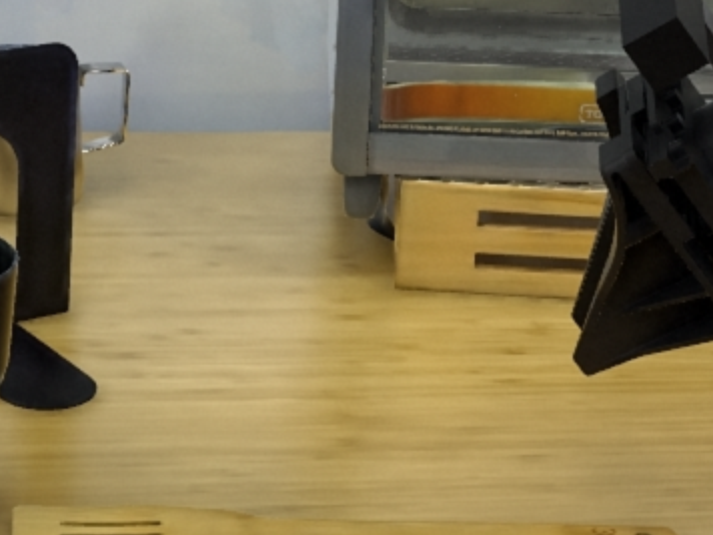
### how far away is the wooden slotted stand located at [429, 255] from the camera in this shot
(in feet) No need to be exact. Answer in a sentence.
The wooden slotted stand located at [429, 255] is at a depth of 5 feet.

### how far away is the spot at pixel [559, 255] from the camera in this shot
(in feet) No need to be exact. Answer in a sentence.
The spot at pixel [559, 255] is at a depth of 5 feet.

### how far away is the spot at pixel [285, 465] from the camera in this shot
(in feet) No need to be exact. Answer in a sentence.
The spot at pixel [285, 465] is at a depth of 4 feet.

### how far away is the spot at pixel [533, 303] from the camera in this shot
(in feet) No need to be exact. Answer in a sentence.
The spot at pixel [533, 303] is at a depth of 5 feet.

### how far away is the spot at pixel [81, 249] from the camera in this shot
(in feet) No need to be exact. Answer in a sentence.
The spot at pixel [81, 249] is at a depth of 5 feet.

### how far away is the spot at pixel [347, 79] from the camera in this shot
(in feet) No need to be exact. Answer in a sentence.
The spot at pixel [347, 79] is at a depth of 5 feet.

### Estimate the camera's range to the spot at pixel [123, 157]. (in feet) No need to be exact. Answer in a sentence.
Relative to the camera, the spot at pixel [123, 157] sits at a depth of 5 feet.

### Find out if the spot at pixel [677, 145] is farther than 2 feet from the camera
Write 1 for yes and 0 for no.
1

